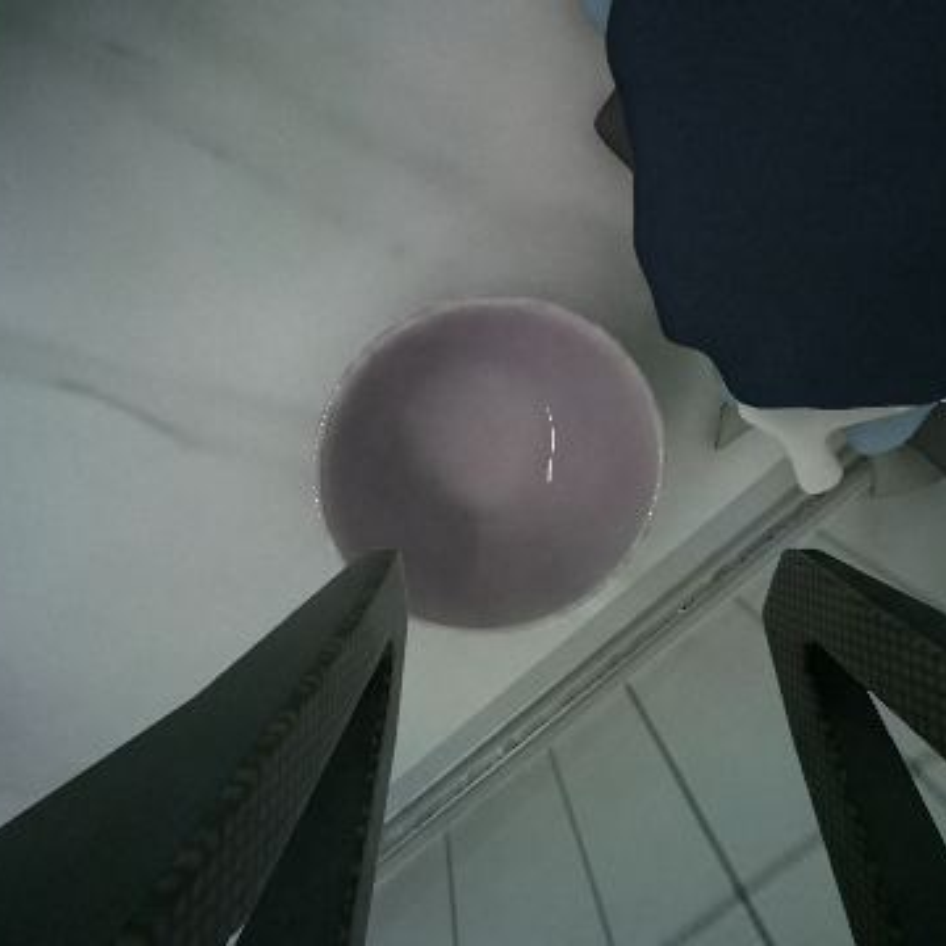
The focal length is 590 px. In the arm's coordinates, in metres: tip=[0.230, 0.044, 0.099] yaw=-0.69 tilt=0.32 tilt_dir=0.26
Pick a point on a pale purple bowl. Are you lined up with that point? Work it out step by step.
Pale purple bowl: at (545, 508)
Where the gripper would land: (461, 383)
Offset right in the picture: about 0.032 m
Offset up in the picture: about -0.051 m
Picture right, in the arm's axes = (cos(yaw), sin(yaw)) = (cos(-0.69), sin(-0.69)) = (0.771, -0.637)
Picture up, in the arm's axes = (-sin(yaw), cos(yaw)) = (0.637, 0.771)
Move = offset right * picture right + offset up * picture up = 0.032 * (0.771, -0.637) + (-0.051) * (0.637, 0.771) = (-0.008, -0.060) m
New position = tip + move = (0.230, 0.044) + (-0.008, -0.060) = (0.222, -0.016) m
Distance to move = sqrt((-0.008)^2 + (-0.060)^2) = 0.061 m
Lined up (within 0.02 m)? 0.061 >= 0.02, so no
